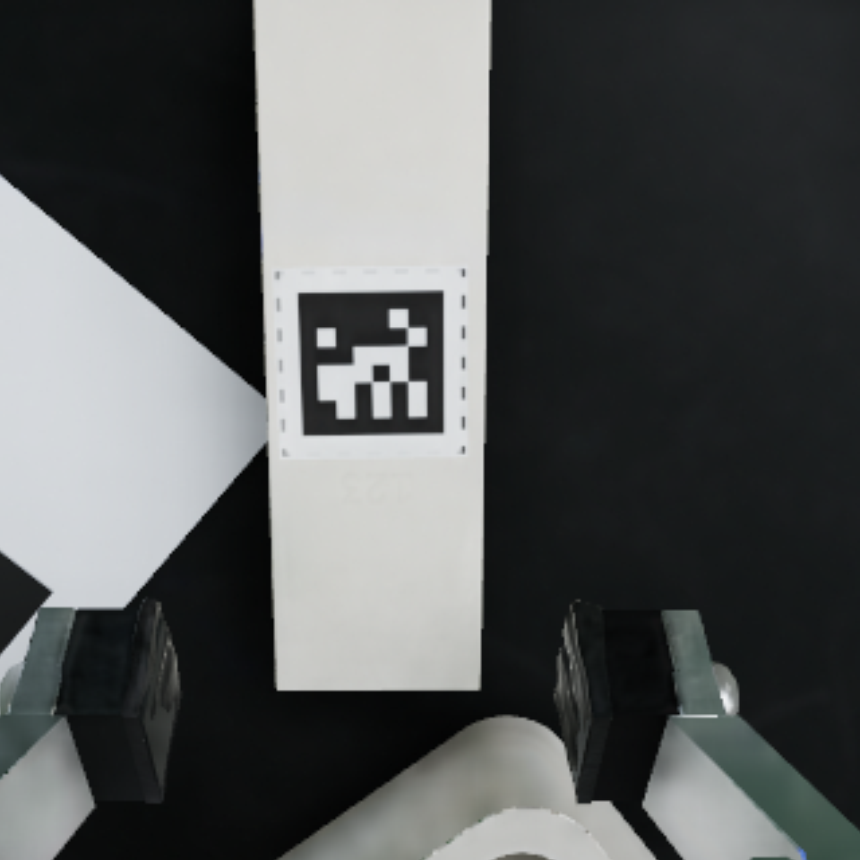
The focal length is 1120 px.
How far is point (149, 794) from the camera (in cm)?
13.0
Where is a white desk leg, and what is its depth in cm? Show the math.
Pixel: (396, 216)
Edge pixels: (266, 345), (486, 345)
Apparent span = 486 - 266 = 220 px
Real span ~ 3.0 cm
Distance = focal length * real span / apparent span = 1120 * 3.0 / 220 = 15.3 cm
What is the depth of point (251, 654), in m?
0.196
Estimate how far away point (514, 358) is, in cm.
18.3
